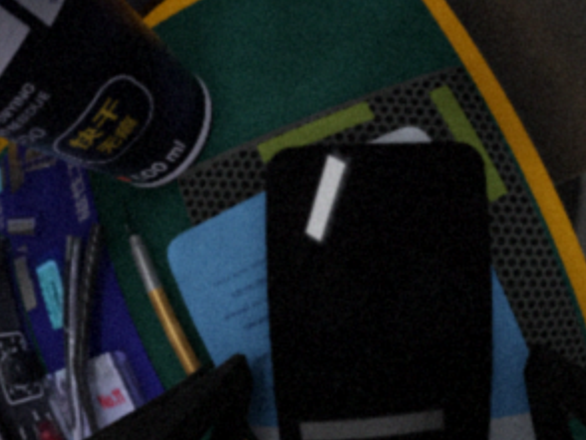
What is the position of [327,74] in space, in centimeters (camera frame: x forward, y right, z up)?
(16.1, 1.4, 6.8)

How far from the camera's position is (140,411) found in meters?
0.095

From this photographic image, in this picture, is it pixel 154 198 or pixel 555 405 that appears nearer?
pixel 555 405

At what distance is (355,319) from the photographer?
4.48 inches

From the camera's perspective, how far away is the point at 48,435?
0.528 feet

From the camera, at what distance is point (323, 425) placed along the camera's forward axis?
113 mm

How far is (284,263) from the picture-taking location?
0.121 metres

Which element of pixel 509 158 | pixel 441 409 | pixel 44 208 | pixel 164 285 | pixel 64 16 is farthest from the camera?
pixel 44 208

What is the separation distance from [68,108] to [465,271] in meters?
0.134

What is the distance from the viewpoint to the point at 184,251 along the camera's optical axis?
133mm

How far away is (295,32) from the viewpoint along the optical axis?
16.7 cm

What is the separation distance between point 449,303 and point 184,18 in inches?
7.84

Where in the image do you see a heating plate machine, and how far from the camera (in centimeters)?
[22, 399], 16.4 centimeters

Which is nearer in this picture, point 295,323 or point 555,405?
point 555,405

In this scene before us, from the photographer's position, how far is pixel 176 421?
0.229 ft

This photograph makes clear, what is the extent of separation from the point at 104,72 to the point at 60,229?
0.129 meters

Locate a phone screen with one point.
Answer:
(377, 413)

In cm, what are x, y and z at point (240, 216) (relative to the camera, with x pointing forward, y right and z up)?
(12.9, -1.9, 0.1)

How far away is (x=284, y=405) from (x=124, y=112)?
0.113 meters
